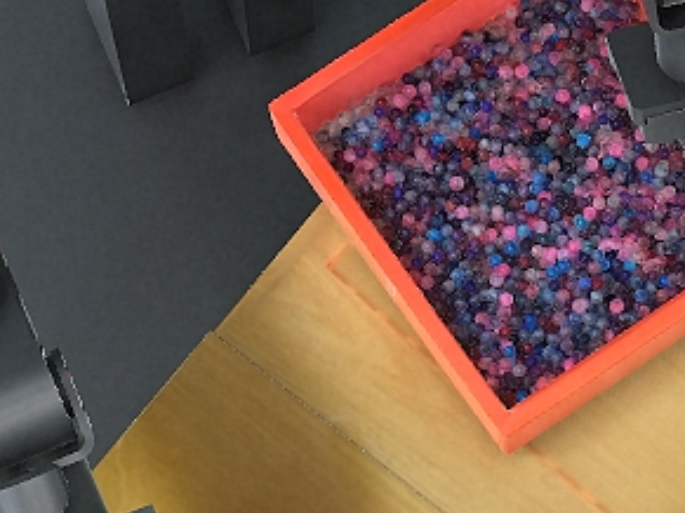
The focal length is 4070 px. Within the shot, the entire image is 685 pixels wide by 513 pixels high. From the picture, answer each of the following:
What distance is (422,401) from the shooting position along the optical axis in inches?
92.98

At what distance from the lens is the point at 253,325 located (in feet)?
7.79

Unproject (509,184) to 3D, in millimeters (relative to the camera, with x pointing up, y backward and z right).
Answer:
(42, -2355, 97)

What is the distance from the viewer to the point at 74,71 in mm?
2921

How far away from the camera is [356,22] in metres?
2.93

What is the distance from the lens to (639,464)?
2.35 metres

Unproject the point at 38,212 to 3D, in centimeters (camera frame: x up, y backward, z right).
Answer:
(3.1, -289.5, -21.5)

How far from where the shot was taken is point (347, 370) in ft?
7.77

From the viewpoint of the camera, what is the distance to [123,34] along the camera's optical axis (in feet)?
9.07

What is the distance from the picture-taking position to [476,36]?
94.62 inches

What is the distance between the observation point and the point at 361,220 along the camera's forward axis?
2333 millimetres

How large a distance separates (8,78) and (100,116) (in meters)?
0.07

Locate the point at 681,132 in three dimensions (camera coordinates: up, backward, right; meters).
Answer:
(0.067, -2.220, 0.185)
